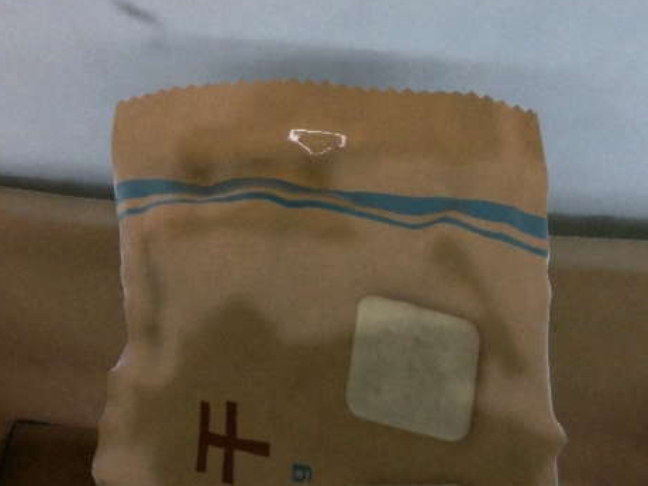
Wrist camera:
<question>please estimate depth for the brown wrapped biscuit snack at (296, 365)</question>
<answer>approximately 10.0 centimetres</answer>
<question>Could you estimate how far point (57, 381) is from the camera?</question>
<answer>approximately 29.1 centimetres</answer>
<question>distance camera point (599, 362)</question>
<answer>approximately 22.0 centimetres</answer>
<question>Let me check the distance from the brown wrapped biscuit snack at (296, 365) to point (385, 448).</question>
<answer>approximately 1.4 centimetres</answer>
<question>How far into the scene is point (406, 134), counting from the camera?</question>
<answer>approximately 11.5 centimetres</answer>
